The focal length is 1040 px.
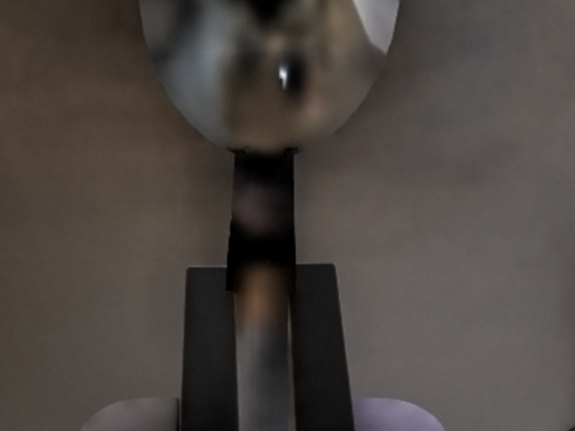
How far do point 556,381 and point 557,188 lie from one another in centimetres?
4.9

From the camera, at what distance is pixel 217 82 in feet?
0.438

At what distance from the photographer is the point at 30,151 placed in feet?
0.643

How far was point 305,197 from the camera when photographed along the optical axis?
203 mm

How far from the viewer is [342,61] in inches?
5.19

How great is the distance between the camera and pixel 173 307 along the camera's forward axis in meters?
0.216

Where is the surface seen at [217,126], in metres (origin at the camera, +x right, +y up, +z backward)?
(-0.009, 0.012, -0.135)

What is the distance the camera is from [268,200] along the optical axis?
5.47 inches

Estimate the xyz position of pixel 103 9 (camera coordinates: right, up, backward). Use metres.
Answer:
(-0.032, 0.036, -0.182)

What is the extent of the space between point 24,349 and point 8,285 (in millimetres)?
17

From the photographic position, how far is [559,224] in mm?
208

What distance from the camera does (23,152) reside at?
19.6cm

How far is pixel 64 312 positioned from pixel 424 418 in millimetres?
109

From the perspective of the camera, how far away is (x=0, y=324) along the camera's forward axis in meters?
0.217

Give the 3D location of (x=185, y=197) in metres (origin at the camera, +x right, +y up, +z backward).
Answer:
(-0.020, 0.004, -0.202)

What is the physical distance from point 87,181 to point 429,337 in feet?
0.261
